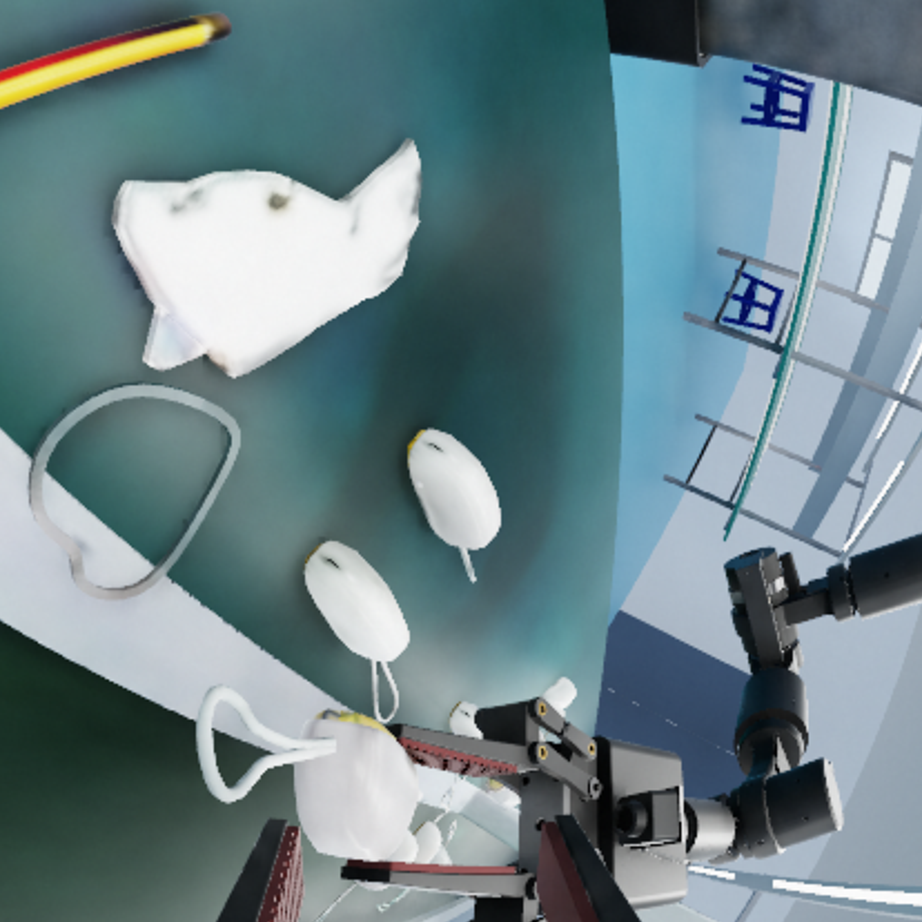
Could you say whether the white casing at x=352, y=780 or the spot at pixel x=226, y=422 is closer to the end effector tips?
the white casing at x=352, y=780
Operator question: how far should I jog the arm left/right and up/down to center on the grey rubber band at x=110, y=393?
left by 92 millimetres, then up by 114 millimetres
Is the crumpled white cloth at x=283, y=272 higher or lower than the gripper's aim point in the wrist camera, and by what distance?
up by 158 millimetres
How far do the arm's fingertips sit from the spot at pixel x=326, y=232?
about 198 millimetres
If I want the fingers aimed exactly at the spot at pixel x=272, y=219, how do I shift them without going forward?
left by 47 millimetres, then up by 173 millimetres
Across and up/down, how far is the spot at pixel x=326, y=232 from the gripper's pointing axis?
left by 31 millimetres, then up by 175 millimetres
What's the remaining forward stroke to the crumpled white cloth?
about 78 millimetres
